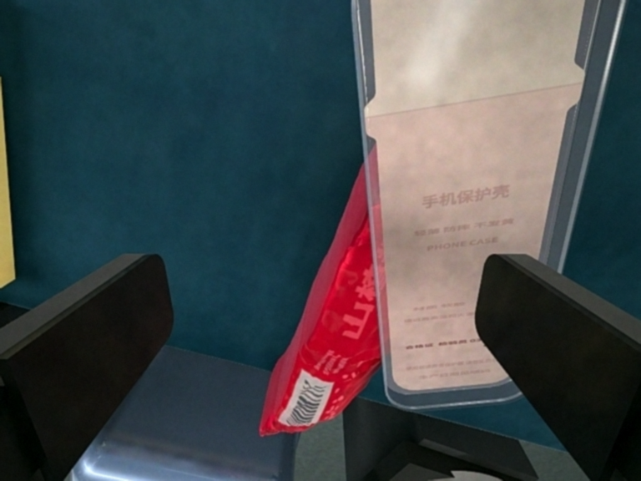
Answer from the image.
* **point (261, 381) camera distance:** 383 mm
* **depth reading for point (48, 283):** 206 mm
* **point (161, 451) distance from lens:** 284 mm
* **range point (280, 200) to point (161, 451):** 269 mm
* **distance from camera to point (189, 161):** 169 mm
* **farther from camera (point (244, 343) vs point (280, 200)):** Point (244, 343)
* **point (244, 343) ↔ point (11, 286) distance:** 158 mm
